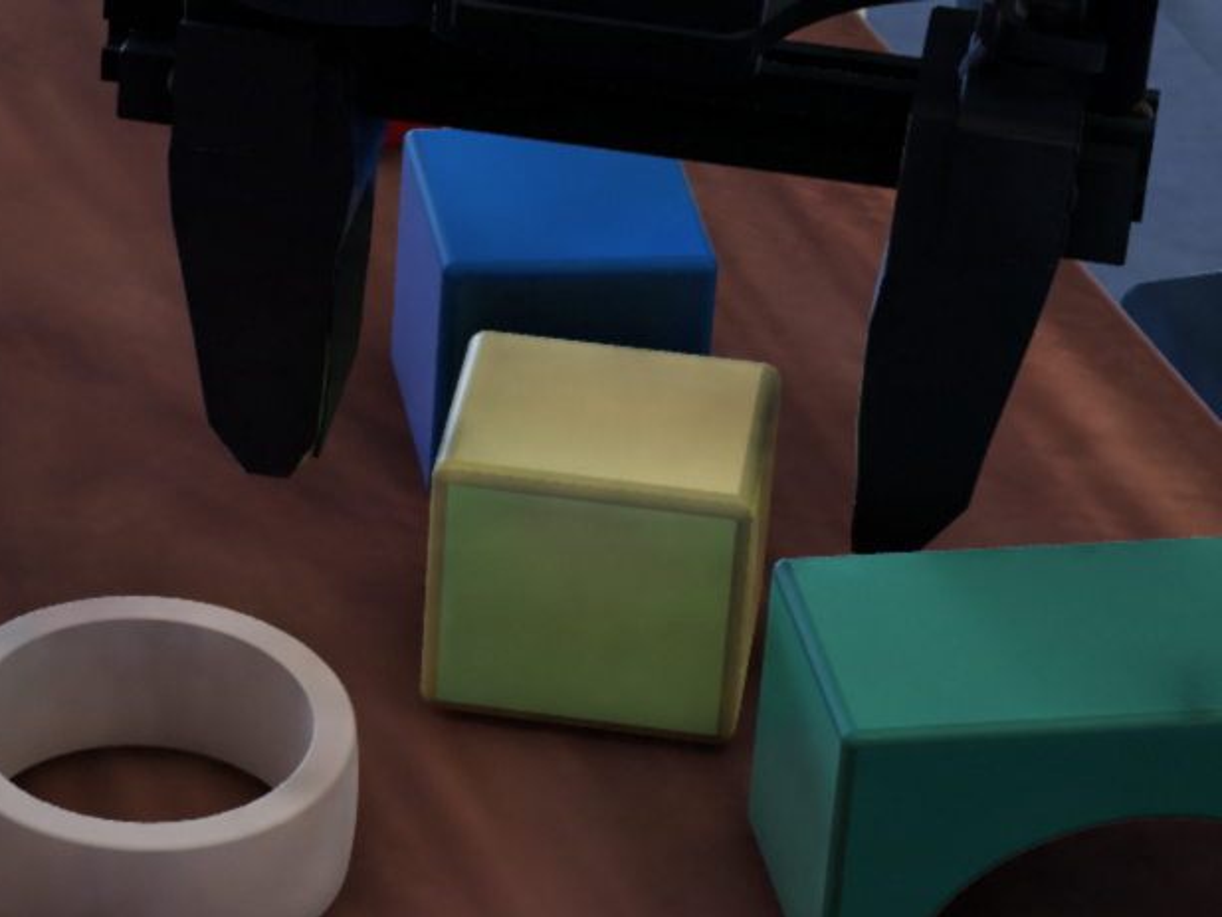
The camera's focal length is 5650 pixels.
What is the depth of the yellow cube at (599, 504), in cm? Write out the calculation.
Real span ≈ 3.8 cm
Opposite edges: (574, 724), (618, 347)
Span in pixels = √((618 − 574)² + (724 − 347)²) = 380 px
Depth = focal length × real span ÷ span in pixels = 5650 × 3.8 ÷ 380 = 56.5 cm
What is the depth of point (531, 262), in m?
0.577
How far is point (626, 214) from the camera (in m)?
0.586
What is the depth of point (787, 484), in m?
0.600
